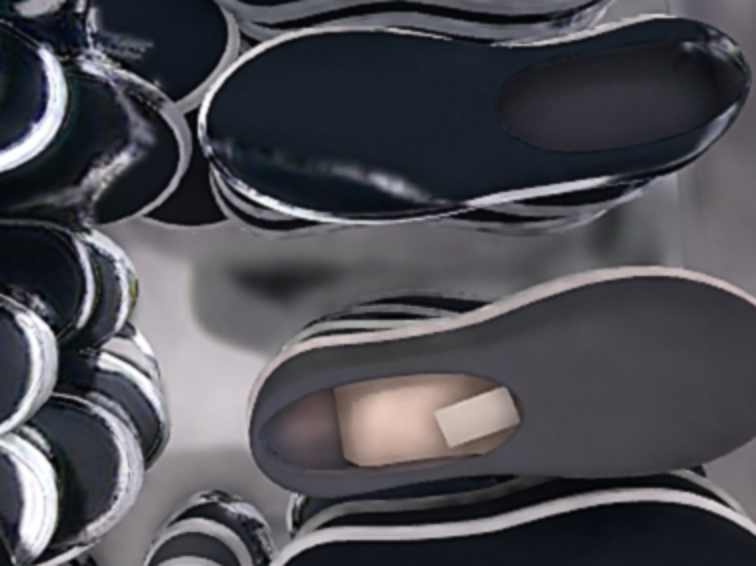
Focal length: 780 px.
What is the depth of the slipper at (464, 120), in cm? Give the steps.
Actual span: about 23.3 cm
Opposite edges: (198, 130), (739, 110)
Span in the image = sqrt((739 - 198)^2 + (130 - 110)^2) = 541 px
Distance from the camera = focal length * actual span / span in the image = 780 * 23.3 / 541 = 33.6 cm
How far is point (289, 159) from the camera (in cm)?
34.9
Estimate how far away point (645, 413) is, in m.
0.315
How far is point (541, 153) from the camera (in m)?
0.331
